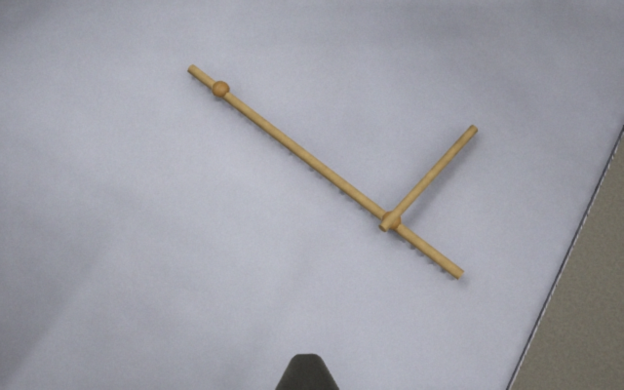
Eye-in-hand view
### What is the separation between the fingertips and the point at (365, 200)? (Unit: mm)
69 millimetres.

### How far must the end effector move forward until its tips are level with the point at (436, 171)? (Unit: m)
0.072 metres.

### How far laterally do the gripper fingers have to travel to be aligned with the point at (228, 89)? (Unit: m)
Left 0.021 metres.

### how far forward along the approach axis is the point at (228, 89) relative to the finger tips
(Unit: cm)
9.6 centimetres.

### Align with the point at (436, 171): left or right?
Right.

